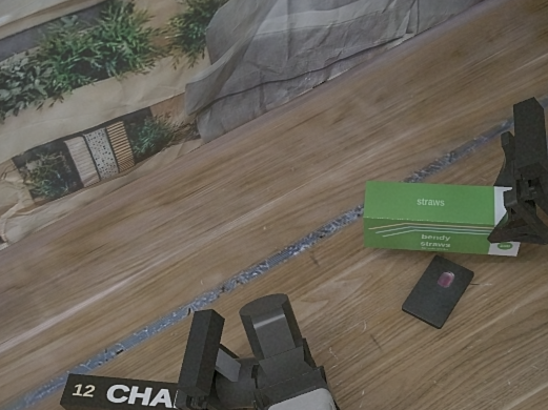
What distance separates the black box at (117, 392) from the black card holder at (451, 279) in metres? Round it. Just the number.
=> 0.5
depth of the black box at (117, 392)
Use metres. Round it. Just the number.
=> 1.0
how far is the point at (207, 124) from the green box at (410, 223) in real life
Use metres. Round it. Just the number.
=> 0.4
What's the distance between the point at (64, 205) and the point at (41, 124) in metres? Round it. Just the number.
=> 0.2
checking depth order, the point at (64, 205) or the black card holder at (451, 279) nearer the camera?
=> black card holder at (451, 279)
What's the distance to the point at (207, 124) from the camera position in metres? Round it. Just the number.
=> 1.3
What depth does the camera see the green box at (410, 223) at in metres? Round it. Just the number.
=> 1.0
